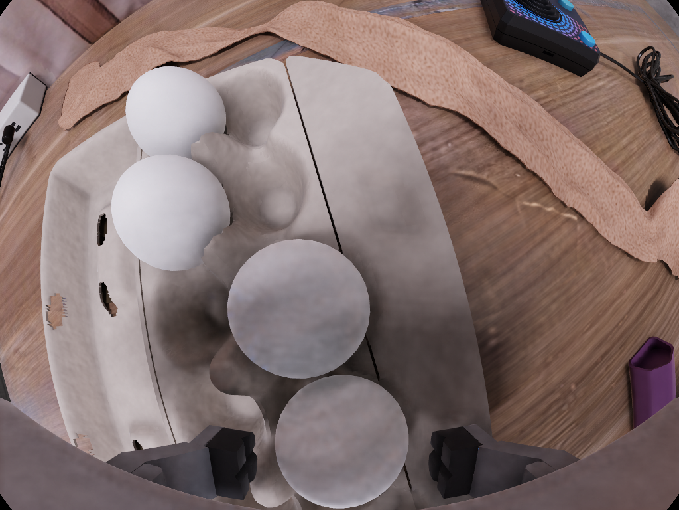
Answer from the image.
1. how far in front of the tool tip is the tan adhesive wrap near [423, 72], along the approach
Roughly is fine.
0.04 m
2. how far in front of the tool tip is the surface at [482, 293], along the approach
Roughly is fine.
0.05 m
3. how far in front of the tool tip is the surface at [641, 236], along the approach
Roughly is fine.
0.03 m
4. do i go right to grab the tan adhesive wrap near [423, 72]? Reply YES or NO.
YES
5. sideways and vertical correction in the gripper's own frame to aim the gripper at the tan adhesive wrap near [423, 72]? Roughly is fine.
0.05 m to the right; 0.19 m up
